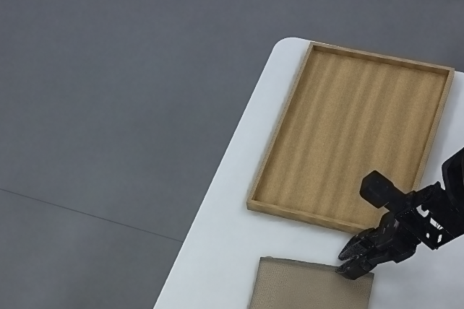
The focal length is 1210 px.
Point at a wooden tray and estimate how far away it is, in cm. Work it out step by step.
Location: (345, 53)
Opposite edges: (313, 46), (449, 71)
Size in pixels = sqrt((449 - 313)**2 + (71 - 46)**2) = 138 px
Physical size ~ 28.2 cm
Depth = focal length * physical size / size in pixels = 1210 * 28.2 / 138 = 247.3 cm
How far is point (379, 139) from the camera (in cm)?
236.5
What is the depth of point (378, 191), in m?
2.024
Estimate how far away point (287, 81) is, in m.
2.488
